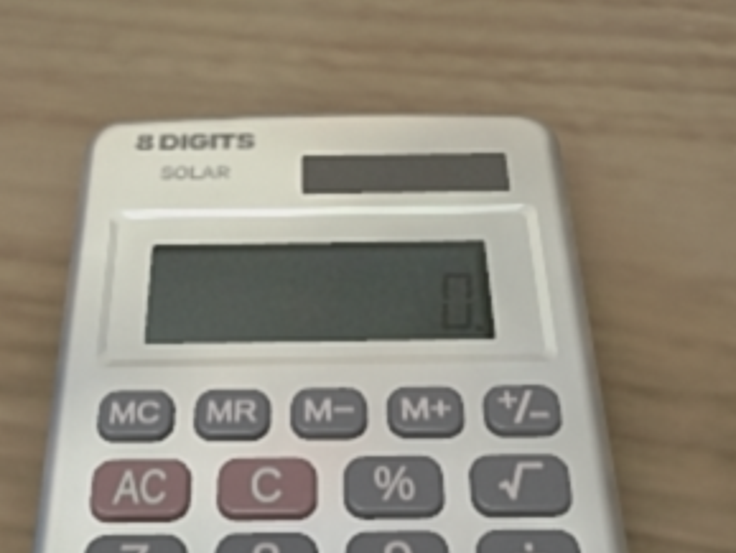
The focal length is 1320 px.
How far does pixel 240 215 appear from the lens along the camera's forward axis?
150 mm

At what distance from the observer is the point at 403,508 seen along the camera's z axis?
0.129 m

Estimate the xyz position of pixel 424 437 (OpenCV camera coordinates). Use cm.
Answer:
(0.5, 1.6, 13.4)

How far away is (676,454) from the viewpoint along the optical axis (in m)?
0.142

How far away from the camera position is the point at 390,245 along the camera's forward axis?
0.485ft

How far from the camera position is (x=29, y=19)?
0.577ft

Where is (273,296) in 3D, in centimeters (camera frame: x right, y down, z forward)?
(-1.0, 0.2, 14.4)

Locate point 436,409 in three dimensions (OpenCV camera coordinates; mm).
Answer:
(7, 13, 135)

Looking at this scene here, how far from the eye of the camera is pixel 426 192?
0.152 m

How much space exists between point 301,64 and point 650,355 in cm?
5.9

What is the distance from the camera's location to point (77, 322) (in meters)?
0.141

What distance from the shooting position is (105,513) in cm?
12.8

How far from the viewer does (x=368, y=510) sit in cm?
12.9
